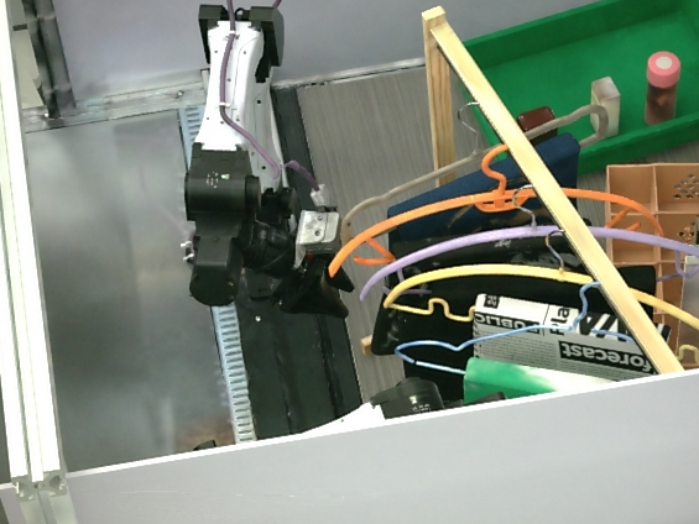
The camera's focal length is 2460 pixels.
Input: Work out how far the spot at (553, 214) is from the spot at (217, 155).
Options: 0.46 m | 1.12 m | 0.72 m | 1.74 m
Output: 0.46 m
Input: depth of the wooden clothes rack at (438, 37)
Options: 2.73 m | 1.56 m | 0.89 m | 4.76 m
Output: 2.73 m
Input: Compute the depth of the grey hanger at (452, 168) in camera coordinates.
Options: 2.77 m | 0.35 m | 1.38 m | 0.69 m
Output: 2.77 m
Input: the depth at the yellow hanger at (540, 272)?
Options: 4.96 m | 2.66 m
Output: 2.66 m
